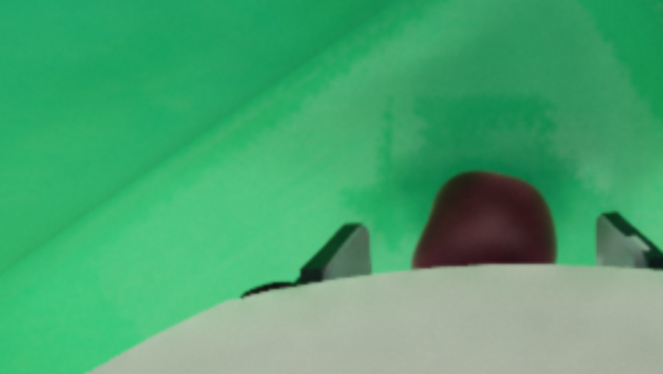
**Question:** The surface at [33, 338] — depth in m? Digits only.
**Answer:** 0.236

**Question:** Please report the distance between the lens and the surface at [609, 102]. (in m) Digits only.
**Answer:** 0.147

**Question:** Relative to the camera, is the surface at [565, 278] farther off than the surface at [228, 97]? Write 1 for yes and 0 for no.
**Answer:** 0

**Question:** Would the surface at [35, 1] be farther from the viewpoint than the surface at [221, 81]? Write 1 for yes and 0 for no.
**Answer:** 0

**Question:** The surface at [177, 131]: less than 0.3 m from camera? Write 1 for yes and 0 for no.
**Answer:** 1

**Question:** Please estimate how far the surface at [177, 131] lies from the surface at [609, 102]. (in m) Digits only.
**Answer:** 0.167

